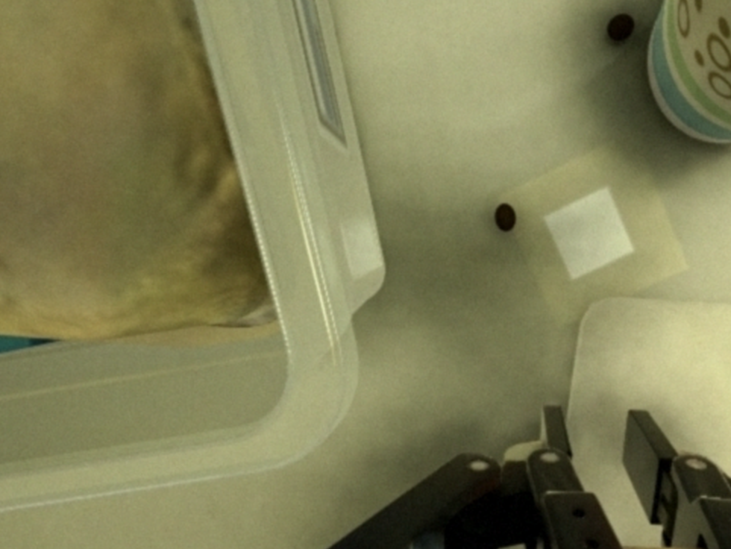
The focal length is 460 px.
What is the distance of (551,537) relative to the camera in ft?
0.24

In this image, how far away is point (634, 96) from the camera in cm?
15.7

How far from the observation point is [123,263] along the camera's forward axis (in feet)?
0.37

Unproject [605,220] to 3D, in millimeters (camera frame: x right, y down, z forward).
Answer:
(98, -21, 163)

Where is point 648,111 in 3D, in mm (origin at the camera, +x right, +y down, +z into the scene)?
(110, -62, 156)

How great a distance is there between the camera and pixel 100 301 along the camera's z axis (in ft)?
0.37

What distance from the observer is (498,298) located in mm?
179

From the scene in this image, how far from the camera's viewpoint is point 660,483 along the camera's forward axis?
0.329 feet

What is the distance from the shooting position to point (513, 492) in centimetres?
10.0

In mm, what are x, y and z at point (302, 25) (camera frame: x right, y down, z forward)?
(-8, -63, 143)

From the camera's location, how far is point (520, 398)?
0.581 ft

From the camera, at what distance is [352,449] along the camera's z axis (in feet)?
0.67
